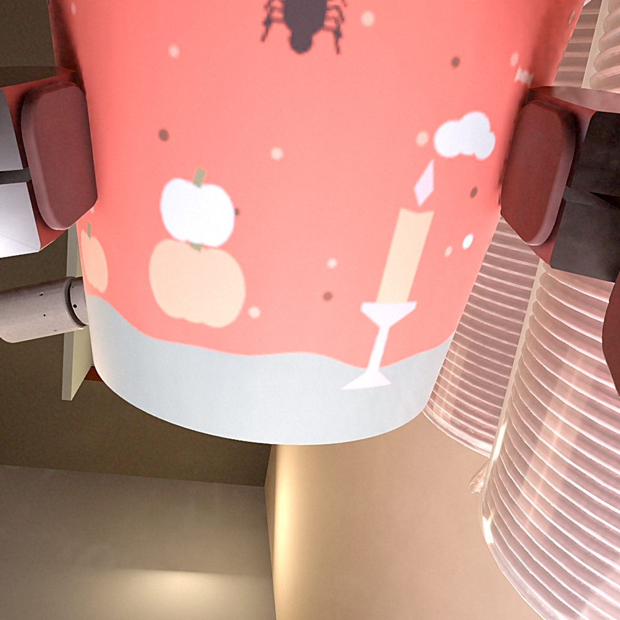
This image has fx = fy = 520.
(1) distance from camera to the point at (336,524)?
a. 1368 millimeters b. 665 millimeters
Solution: a.
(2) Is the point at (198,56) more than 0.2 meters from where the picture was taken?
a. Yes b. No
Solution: b.
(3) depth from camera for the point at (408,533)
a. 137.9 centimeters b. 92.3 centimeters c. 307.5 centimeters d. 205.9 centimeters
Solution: b.
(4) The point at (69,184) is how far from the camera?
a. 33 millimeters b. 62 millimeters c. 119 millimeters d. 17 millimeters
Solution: c.
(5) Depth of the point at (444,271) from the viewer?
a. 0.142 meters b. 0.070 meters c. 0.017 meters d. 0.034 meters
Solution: a.
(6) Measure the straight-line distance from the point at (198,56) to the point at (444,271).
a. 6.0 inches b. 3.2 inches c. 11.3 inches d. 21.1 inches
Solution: b.
